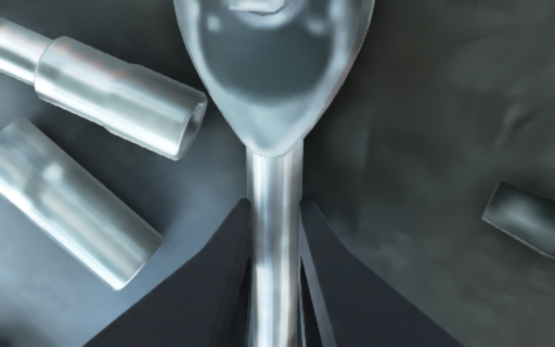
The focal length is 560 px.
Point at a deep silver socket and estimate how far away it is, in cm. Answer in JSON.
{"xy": [51, 203], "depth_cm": 14.5}
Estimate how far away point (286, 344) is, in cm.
15.7
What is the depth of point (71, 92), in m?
0.129
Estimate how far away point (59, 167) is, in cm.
14.8
